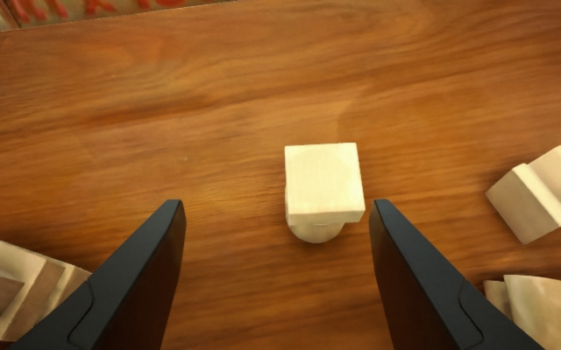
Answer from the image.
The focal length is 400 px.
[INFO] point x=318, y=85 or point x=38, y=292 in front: point x=38, y=292
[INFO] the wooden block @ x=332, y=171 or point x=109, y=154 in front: wooden block @ x=332, y=171
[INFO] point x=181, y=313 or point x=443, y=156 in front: point x=181, y=313
